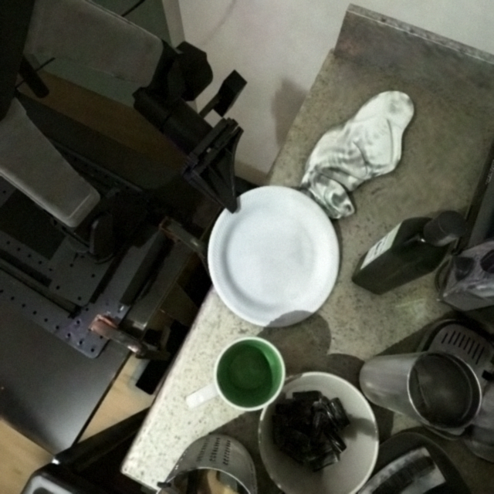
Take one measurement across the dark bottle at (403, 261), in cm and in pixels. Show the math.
Actual size ≈ 7.4 cm
Opposite edges: (383, 237), (417, 278)
Apparent size = √((417 − 383)² + (278 − 237)²) = 53 px
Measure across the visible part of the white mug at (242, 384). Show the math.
Actual size ≈ 7.5 cm
Opposite edges: (215, 364), (268, 404)
Apparent size = √((268 − 215)² + (404 − 364)²) = 66 px
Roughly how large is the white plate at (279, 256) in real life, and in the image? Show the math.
Actual size ≈ 21.9 cm
Opposite edges: (273, 186), (273, 327)
Apparent size = 327 − 186 = 141 px
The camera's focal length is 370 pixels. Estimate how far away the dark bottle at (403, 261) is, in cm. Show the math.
Distance from the camera = focal length × actual size ÷ apparent size = 370 × 7.4 ÷ 53 = 51.7 cm
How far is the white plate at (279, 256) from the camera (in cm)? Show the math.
Distance from the camera = focal length × actual size ÷ apparent size = 370 × 21.9 ÷ 141 = 57.5 cm
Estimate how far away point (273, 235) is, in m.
0.594
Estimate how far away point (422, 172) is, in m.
0.676
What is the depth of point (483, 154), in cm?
68.9
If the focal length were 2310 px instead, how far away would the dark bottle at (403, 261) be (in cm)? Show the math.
Distance from the camera = focal length × actual size ÷ apparent size = 2310 × 7.4 ÷ 53 = 322.5 cm
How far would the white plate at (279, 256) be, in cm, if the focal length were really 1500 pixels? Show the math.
Distance from the camera = focal length × actual size ÷ apparent size = 1500 × 21.9 ÷ 141 = 233.0 cm
